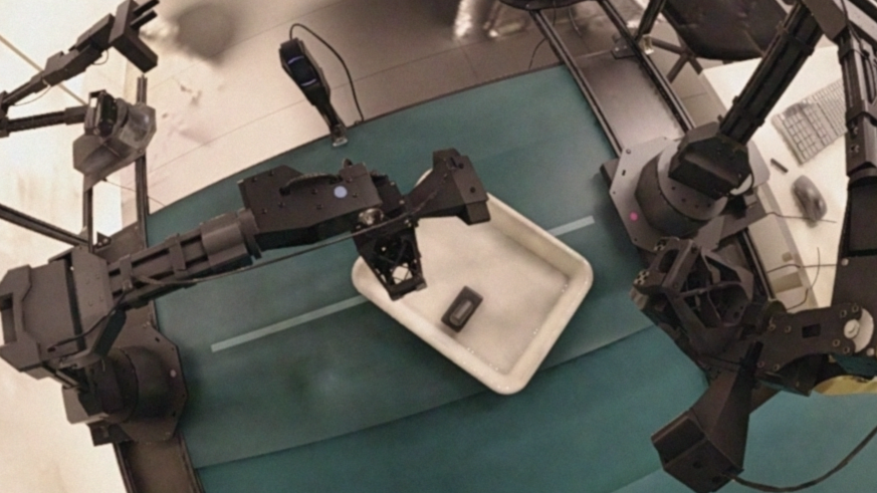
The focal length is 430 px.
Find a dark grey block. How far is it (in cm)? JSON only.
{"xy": [468, 299], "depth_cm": 60.5}
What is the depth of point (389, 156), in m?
0.691
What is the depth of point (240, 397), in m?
0.618
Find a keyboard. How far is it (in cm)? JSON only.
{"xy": [801, 125], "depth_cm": 66.0}
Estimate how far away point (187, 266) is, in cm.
32.0
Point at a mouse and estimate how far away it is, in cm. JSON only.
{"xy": [803, 187], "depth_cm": 62.6}
